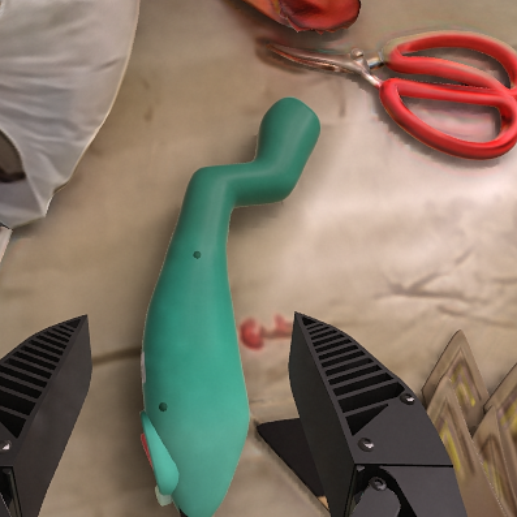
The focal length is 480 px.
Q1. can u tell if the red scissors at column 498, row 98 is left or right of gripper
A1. Right

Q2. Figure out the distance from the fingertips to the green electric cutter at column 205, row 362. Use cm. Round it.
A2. About 5 cm

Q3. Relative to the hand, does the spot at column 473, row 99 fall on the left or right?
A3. Right

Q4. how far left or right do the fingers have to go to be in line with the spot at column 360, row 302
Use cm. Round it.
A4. 10 cm right

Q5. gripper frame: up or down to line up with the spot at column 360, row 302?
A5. Down

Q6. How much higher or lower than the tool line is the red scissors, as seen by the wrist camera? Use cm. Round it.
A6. 6 cm up

